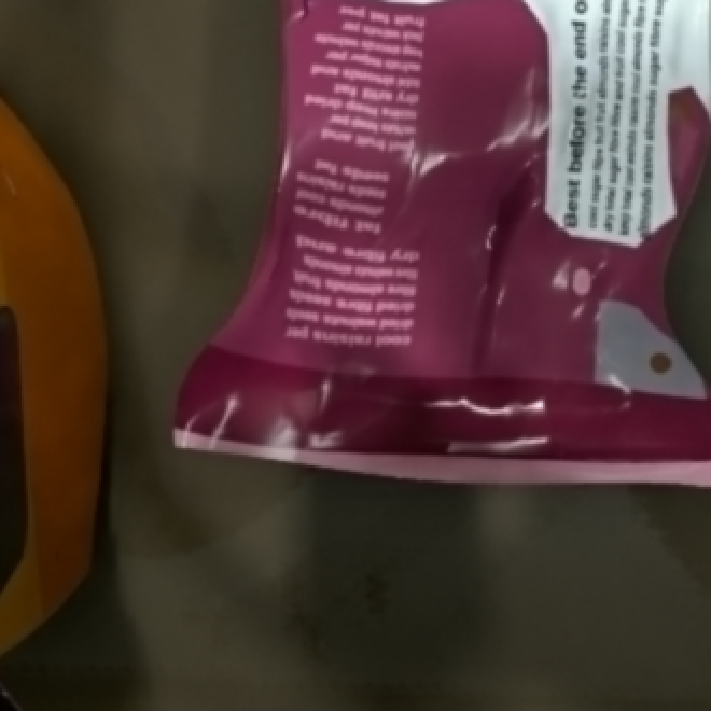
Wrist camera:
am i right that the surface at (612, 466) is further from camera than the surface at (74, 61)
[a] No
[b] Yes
a
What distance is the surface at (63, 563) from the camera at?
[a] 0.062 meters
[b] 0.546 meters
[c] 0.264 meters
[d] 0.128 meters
c
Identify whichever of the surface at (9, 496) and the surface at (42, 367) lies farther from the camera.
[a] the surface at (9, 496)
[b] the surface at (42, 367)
b
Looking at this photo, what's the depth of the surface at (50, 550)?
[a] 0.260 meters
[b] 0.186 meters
a
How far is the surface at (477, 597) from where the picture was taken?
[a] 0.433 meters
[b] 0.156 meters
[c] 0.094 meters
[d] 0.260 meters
d
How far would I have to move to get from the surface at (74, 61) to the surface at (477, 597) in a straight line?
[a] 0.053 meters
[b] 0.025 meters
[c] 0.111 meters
c
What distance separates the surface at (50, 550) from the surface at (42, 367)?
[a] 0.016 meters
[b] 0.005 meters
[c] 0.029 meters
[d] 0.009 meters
c
